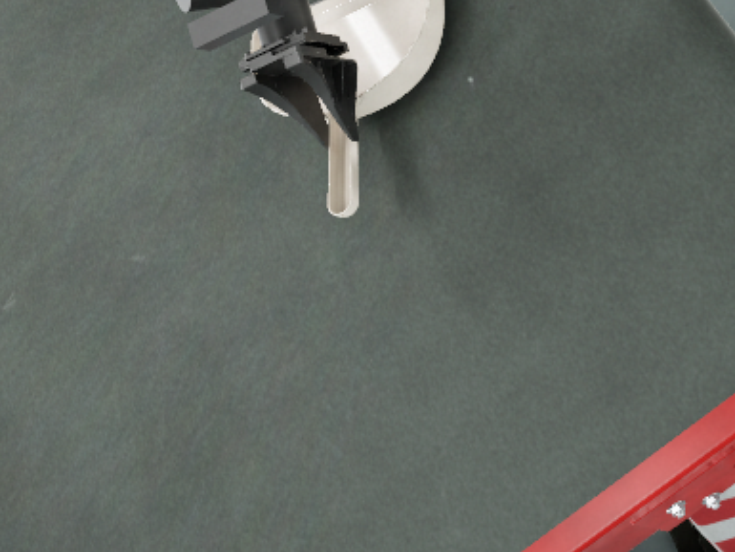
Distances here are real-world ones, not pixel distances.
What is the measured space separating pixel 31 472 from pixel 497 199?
2.122 ft

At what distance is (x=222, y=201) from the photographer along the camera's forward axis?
1.750m

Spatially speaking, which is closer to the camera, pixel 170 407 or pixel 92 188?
pixel 170 407

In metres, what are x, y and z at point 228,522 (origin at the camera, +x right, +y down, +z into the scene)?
(-0.147, 0.260, 1.656)

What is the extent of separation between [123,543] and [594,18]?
75.7 cm

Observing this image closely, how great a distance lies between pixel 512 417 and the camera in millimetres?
1505

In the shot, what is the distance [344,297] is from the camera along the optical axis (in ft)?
5.371

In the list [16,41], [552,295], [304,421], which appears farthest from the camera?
[16,41]

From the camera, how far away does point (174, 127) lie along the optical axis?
180.9cm

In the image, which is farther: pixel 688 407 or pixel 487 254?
pixel 487 254

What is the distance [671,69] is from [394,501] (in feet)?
1.652

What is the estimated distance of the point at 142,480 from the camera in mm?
1728

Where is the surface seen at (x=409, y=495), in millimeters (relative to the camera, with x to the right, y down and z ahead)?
(42, 218, 1547)

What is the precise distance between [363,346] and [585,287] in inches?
9.90

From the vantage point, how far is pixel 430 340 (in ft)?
5.156

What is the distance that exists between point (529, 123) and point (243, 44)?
15.25 inches

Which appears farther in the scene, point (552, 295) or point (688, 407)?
point (552, 295)

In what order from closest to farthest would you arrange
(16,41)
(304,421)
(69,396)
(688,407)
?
1. (688,407)
2. (304,421)
3. (69,396)
4. (16,41)

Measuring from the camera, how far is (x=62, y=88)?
1916mm

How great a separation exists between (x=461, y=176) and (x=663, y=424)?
1.120 ft

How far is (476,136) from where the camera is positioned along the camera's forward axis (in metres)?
1.593

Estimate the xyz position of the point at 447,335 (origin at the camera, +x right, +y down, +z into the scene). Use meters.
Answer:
(0.080, 0.059, 1.562)

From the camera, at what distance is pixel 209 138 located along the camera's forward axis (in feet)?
5.835
